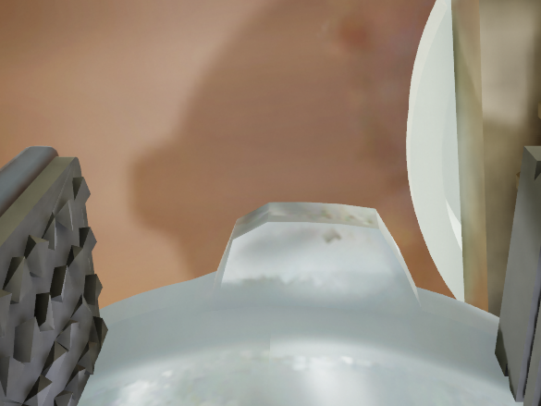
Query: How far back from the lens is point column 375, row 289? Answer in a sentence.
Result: The camera is separated from point column 375, row 289 by 7.7cm.
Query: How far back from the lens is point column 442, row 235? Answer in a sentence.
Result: The camera is separated from point column 442, row 235 by 12.9cm.
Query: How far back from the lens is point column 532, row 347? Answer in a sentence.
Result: The camera is separated from point column 532, row 347 by 6.6cm.
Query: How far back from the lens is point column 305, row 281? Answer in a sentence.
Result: The camera is separated from point column 305, row 281 by 7.7cm.
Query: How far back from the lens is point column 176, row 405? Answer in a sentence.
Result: The camera is separated from point column 176, row 405 by 6.7cm.
